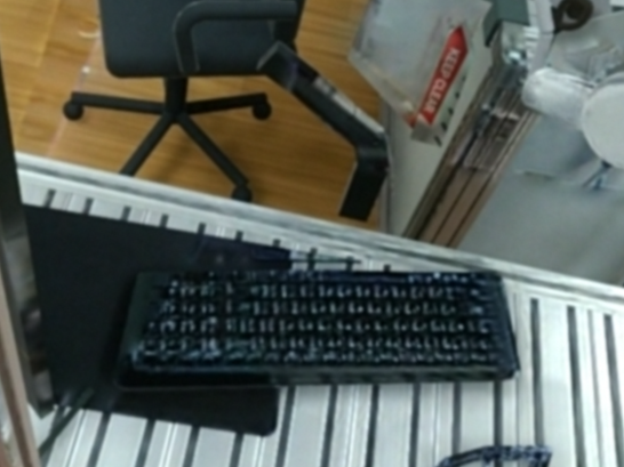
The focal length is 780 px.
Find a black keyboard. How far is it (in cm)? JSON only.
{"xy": [262, 321], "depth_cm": 74.5}
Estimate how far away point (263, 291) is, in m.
0.766
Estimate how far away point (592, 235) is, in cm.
134.6
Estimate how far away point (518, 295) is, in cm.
83.0
